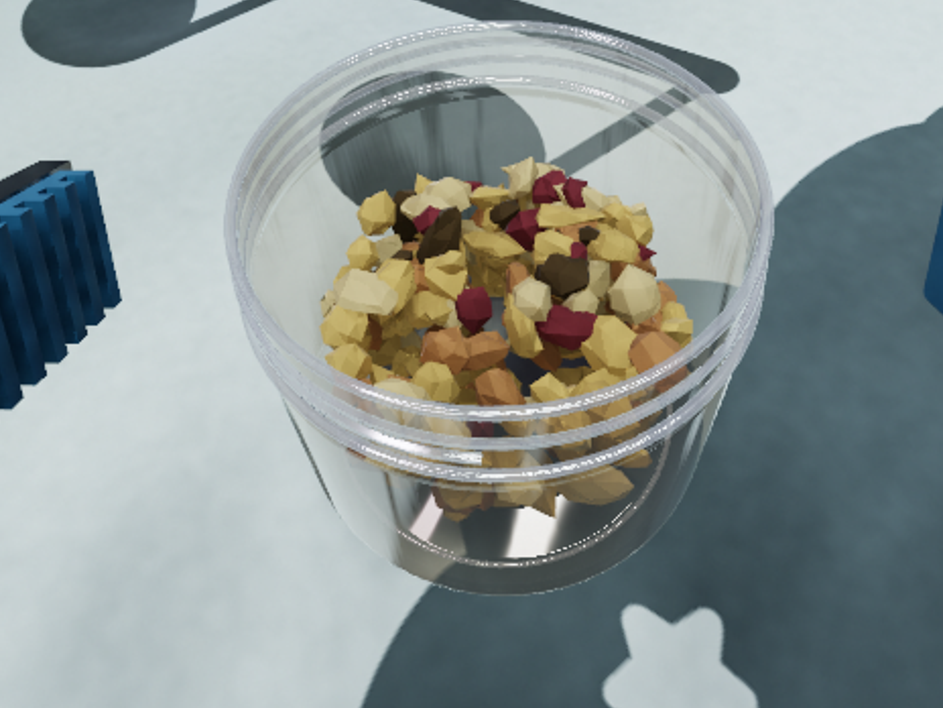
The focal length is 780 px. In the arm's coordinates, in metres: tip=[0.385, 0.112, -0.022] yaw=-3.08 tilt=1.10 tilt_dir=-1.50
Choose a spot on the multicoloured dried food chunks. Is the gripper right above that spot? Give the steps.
Multicoloured dried food chunks: at (545, 324)
Going straight down, the gripper lands at: (510, 424)
Offset right in the image ~ 0.006 m
Offset up in the image ~ 0.019 m
Image right, in the arm's axes = (cos(yaw), sin(yaw)) = (cos(-3.08), sin(-3.08)) = (-0.998, -0.062)
Image up, in the arm's axes = (-sin(yaw), cos(yaw)) = (0.062, -0.998)
Move = offset right * image right + offset up * image up = 0.006 * (-0.998, -0.062) + 0.019 * (0.062, -0.998) = (-0.005, -0.019) m
Target = tip + move = (0.385, 0.112) + (-0.005, -0.019) = (0.380, 0.093) m
Length of the move = sqrt((-0.005)**2 + (-0.019)**2) = 0.01965 m
Lined up (within 0.02 m)? 0.01965 < 0.02, so yes
